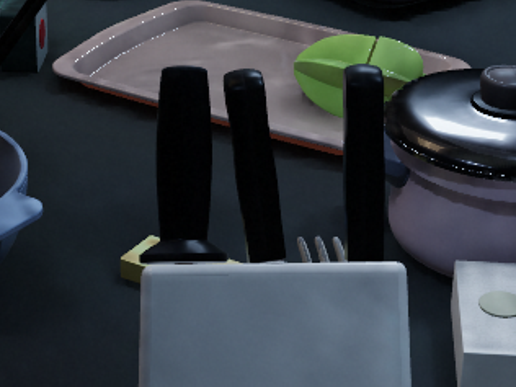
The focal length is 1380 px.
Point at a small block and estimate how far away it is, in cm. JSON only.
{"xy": [487, 312], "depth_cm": 55.3}
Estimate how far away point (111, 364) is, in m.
0.549
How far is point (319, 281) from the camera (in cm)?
36.4
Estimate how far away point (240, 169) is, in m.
0.377
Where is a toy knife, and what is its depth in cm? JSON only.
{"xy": [355, 142], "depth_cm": 37.7}
